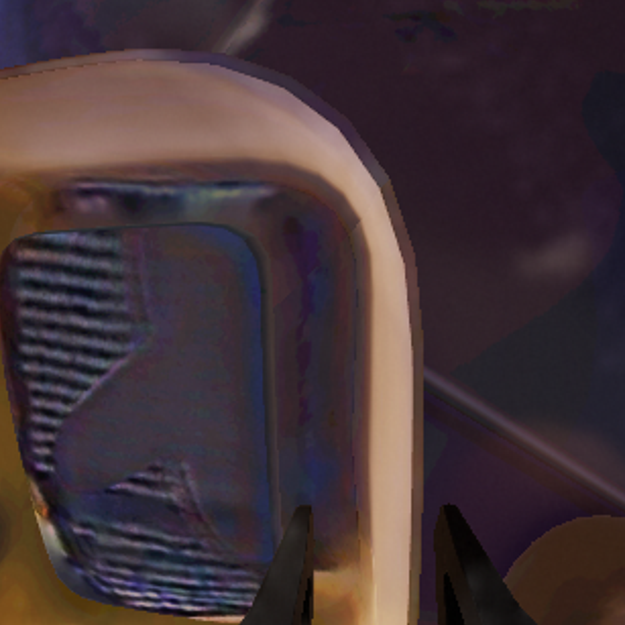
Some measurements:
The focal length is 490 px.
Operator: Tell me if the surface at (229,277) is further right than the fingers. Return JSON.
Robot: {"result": false}
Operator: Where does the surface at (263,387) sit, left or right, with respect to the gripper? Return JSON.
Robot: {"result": "left"}
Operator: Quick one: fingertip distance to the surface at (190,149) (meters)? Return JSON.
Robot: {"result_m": 0.105}
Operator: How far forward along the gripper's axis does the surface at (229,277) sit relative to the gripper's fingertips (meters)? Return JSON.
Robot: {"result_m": 0.057}
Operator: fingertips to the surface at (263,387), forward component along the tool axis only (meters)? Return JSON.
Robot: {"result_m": 0.045}
